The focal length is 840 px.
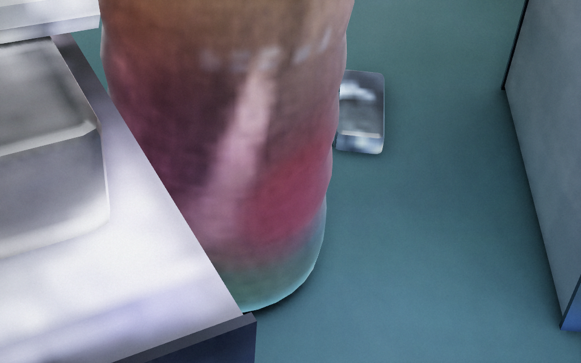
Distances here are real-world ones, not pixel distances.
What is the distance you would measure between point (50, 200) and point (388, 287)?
6.10 inches

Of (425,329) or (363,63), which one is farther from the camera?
(363,63)

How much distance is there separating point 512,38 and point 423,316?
0.18 metres

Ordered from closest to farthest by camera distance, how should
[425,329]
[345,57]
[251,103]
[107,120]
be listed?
[107,120]
[251,103]
[345,57]
[425,329]

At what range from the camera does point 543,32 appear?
308 mm

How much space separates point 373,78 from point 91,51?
0.12m

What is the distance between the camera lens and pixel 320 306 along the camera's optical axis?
262 mm

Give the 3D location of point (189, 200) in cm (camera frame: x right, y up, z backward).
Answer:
(-2.6, -0.5, -22.2)

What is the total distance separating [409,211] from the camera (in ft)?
0.98

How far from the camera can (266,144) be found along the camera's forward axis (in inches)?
8.33

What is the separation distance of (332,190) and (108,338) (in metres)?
0.18

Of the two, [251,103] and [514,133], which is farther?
[514,133]

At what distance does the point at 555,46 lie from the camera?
0.960 ft

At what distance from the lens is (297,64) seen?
19.9 cm

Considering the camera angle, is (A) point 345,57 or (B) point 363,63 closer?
(A) point 345,57

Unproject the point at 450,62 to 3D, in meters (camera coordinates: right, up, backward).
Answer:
(0.071, 0.053, -0.374)

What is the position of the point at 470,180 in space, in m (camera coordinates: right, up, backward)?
(0.067, 0.001, -0.313)

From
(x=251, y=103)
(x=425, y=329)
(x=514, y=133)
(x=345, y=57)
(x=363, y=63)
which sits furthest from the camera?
(x=363, y=63)

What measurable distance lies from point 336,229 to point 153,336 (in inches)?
6.48

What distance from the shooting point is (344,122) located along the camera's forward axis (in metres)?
0.32

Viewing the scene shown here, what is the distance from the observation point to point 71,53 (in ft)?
0.61

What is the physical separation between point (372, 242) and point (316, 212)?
0.147 ft

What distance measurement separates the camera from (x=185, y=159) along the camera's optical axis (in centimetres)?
21.2
